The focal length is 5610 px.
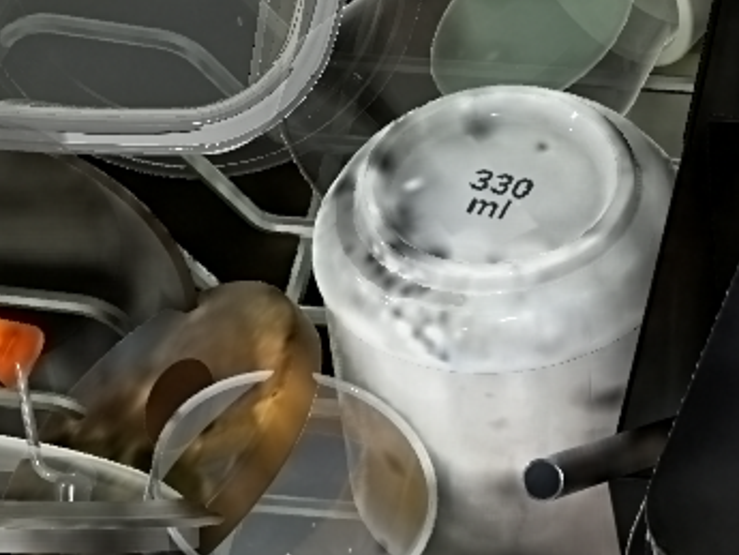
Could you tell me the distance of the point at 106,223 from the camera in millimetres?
1282

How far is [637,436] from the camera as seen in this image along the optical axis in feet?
3.72

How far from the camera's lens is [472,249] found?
3.985ft

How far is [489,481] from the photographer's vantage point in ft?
4.05

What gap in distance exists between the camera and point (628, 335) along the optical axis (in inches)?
47.77

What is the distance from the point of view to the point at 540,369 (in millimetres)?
1209

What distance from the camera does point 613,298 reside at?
1207 mm

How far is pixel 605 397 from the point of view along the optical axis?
1.22m
